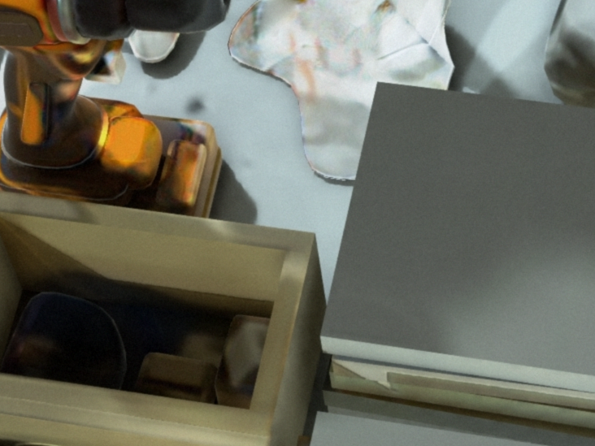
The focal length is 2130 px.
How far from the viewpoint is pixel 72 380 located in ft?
3.49

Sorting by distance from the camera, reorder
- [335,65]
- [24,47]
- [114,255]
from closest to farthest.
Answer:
[24,47] < [114,255] < [335,65]

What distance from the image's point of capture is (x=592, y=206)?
1.03m

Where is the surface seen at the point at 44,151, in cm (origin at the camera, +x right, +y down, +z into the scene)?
(-13.1, -3.7, 109.7)

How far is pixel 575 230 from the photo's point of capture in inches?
40.41

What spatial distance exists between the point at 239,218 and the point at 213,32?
0.12m

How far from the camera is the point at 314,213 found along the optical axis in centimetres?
114.9

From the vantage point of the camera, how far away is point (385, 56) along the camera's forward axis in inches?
46.69

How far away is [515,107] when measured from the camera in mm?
1065

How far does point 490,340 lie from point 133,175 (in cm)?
21.9

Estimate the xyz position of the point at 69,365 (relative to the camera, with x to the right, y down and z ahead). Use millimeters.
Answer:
(-114, 71, 1067)

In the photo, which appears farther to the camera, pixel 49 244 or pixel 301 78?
pixel 301 78

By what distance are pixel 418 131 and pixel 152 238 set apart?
143 millimetres

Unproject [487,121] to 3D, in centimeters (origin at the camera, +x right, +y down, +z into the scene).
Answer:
(9.5, -5.1, 106.2)

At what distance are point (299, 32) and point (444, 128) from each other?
170mm

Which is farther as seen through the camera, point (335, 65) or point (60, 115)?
point (335, 65)

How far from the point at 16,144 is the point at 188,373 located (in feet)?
0.49

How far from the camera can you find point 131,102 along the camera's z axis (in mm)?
1195

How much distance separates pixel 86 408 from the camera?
1.00 meters

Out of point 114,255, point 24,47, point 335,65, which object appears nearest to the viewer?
point 24,47

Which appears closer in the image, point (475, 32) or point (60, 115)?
point (60, 115)

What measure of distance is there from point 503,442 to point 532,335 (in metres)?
0.06

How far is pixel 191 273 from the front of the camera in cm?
107.8
